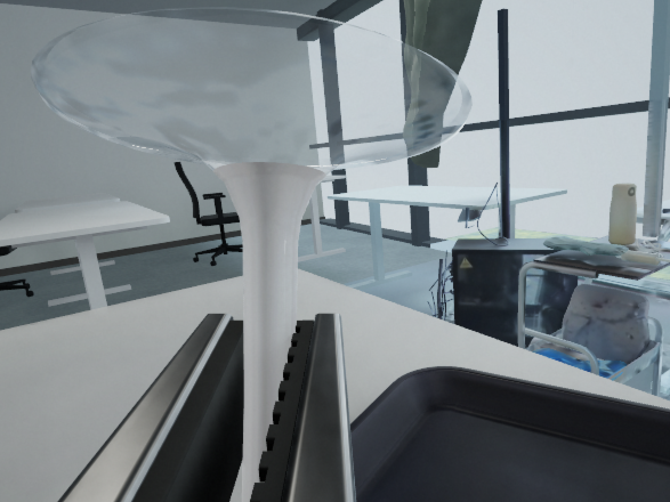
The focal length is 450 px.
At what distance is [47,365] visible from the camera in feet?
1.767

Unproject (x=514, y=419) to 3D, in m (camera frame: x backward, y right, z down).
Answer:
(-0.334, 0.137, 0.129)

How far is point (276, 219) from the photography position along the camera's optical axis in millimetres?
72

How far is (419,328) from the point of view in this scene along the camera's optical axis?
21.21 inches

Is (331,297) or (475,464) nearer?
(475,464)

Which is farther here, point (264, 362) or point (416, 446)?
point (416, 446)

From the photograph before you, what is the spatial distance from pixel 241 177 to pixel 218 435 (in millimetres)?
38

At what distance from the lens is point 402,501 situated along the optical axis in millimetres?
272

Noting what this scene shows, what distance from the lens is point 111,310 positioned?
2.384 feet

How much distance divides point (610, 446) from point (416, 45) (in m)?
0.298

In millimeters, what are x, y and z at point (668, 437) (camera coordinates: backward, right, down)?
(-282, 219, 123)

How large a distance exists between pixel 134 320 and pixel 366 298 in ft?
1.129

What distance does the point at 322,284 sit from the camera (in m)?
0.761

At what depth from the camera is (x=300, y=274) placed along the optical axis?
0.841m

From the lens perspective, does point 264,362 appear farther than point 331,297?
No

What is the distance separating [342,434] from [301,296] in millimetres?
662

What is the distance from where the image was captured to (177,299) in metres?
0.754

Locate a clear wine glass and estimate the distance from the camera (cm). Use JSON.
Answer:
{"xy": [265, 126], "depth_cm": 6.2}
